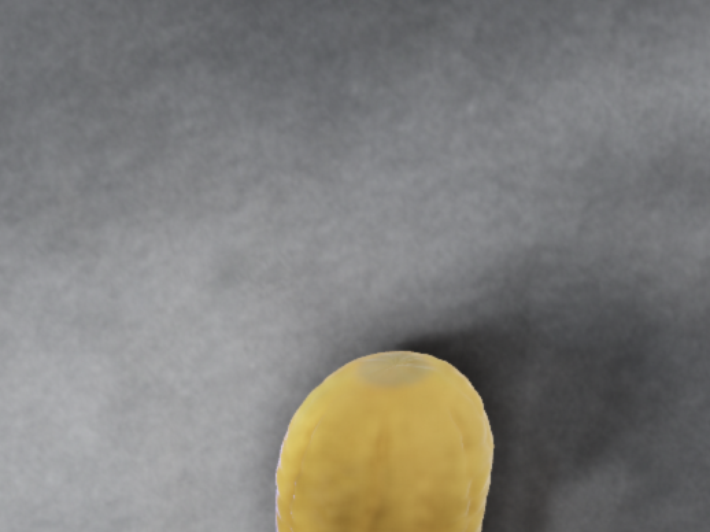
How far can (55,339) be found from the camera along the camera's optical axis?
0.545 feet

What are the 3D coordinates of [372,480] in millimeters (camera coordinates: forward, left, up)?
(120, -3, -37)

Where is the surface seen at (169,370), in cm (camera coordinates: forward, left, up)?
(16.5, 4.3, -2.4)

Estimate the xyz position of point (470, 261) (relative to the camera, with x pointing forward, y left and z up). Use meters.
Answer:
(0.159, -0.027, 0.001)

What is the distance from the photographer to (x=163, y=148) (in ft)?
0.53

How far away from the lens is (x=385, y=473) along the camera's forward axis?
12.0cm

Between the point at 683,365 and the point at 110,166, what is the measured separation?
13.8 cm

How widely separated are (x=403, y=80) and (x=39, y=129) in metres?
0.08

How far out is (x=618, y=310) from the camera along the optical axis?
6.20 inches

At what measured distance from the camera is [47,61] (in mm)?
160

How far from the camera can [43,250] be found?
0.16 meters

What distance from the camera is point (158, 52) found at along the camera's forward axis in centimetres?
15.8

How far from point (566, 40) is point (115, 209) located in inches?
4.25

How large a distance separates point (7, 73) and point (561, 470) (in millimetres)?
155

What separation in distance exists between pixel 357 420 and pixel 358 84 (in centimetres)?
7.5

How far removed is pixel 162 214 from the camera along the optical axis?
0.531 ft

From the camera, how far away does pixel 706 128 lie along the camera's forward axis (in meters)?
0.15
